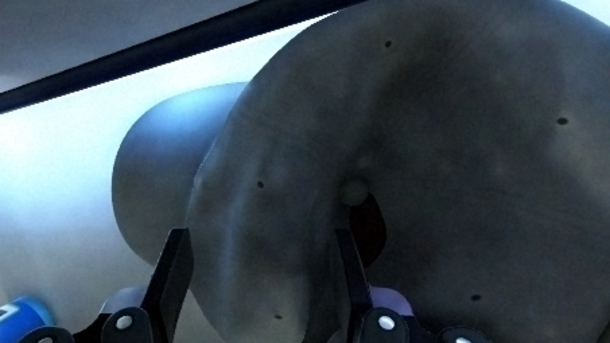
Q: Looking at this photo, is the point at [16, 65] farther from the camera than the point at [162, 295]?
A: Yes
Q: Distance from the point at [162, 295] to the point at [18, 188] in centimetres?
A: In the real scene, the point at [18, 188] and the point at [162, 295] are separated by 28.7 cm, point to point.
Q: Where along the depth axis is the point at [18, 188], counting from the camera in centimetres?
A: Measured from the camera, the point at [18, 188] is 27.4 cm away.
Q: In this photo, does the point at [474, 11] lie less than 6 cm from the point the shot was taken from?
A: No
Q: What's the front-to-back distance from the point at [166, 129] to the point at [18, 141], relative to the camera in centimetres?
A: The depth of the point at [18, 141] minus the depth of the point at [166, 129] comes out to 7.5 cm.
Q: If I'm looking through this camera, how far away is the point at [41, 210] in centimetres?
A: The image puts the point at [41, 210] at a depth of 27.2 cm.
